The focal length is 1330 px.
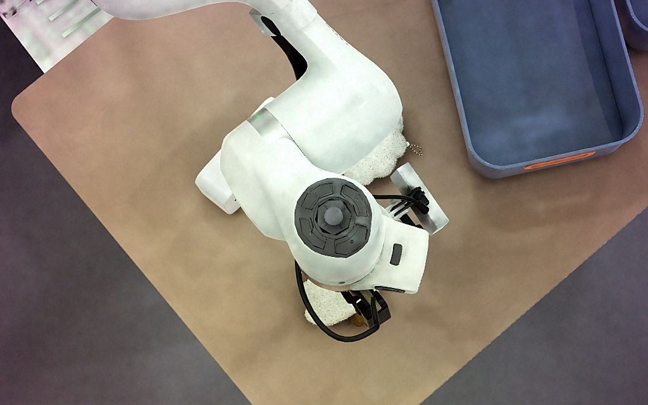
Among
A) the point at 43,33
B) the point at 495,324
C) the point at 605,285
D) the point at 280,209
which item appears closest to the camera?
the point at 280,209

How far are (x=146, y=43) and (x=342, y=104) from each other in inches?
19.46

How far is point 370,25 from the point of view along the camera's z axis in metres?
1.627

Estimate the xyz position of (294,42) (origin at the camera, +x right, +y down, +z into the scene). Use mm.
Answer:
(-27, -146, 1222)

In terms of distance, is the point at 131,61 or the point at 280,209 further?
the point at 131,61

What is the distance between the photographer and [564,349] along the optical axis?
2415 mm

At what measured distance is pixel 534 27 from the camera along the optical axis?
1.604 m

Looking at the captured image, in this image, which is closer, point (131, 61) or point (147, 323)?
point (131, 61)

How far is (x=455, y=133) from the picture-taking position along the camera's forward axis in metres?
1.597

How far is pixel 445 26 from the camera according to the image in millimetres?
1611

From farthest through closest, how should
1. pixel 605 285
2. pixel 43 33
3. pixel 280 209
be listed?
1. pixel 605 285
2. pixel 43 33
3. pixel 280 209

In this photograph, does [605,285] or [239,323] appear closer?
[239,323]

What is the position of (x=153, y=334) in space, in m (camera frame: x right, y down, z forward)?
(-0.314, 0.243, 2.456)

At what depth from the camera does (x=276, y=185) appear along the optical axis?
1.191m

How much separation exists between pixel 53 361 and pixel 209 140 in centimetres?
98.9

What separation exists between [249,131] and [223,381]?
1276mm

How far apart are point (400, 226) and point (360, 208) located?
149 mm

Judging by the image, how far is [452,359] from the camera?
154.6cm

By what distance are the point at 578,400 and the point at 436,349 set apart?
926mm

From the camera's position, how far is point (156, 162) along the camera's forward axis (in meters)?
1.608

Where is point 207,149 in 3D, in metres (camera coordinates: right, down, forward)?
(-0.141, -0.064, 1.608)

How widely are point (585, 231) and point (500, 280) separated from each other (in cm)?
11.5

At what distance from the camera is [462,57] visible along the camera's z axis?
1602 millimetres
